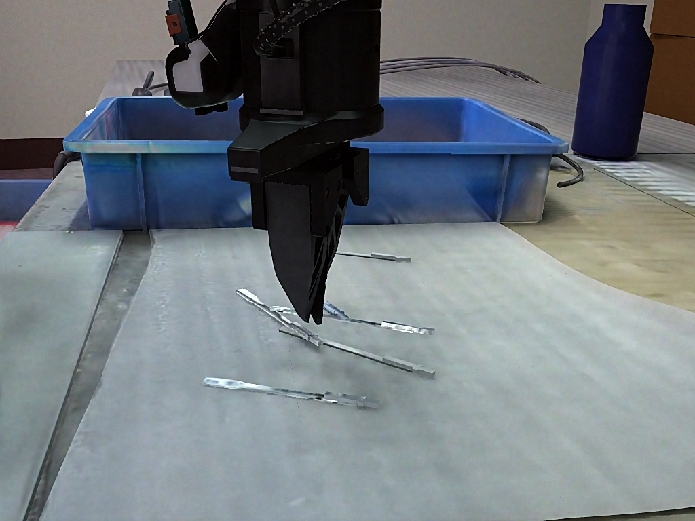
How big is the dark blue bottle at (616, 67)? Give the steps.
Physical size ≈ 19.1 cm
Opposite edges: (604, 159), (625, 4)
Apparent size = √((625 − 604)² + (159 − 4)²) = 156 px
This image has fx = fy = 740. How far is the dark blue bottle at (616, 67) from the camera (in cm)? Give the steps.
Depth = focal length × physical size ÷ apparent size = 740 × 19.1 ÷ 156 = 90.6 cm
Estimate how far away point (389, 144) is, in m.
0.62
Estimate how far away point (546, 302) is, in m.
0.50
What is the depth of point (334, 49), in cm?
33.3
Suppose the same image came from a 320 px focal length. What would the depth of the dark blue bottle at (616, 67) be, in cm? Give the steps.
Depth = focal length × physical size ÷ apparent size = 320 × 19.1 ÷ 156 = 39.2 cm
